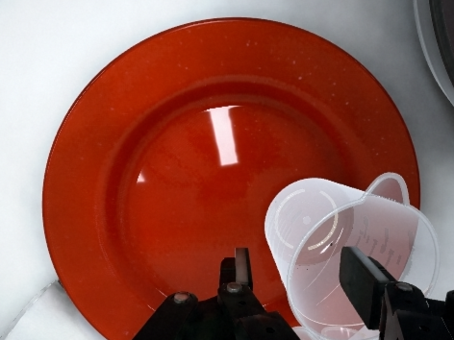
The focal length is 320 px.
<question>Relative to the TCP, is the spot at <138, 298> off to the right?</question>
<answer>No</answer>
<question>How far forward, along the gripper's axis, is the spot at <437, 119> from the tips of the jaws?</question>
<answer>10.3 centimeters</answer>
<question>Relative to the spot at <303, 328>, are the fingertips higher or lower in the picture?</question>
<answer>Higher</answer>
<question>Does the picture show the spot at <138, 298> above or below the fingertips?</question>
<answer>Below</answer>
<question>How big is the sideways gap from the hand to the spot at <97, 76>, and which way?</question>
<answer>Left 11.1 centimeters</answer>
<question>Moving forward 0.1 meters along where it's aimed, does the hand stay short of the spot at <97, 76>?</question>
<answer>No</answer>
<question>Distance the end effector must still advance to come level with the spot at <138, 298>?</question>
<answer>6.2 centimeters</answer>
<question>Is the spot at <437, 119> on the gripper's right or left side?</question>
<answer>Right</answer>
